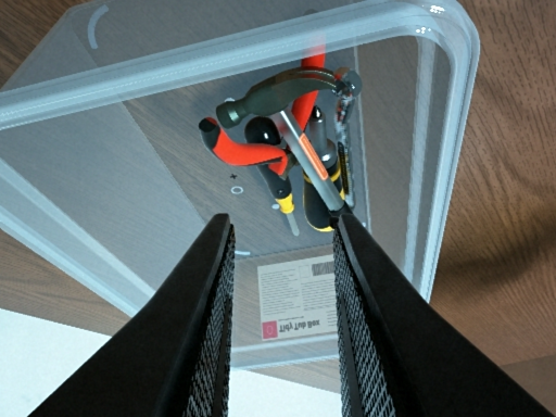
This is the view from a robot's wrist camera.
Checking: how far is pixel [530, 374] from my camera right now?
0.840 m
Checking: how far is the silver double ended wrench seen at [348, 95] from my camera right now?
0.239 m
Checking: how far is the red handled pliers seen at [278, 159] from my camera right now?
0.246 m
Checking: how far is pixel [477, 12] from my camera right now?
0.220 m
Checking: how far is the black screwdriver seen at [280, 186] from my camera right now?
0.295 m
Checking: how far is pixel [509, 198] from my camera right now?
0.365 m
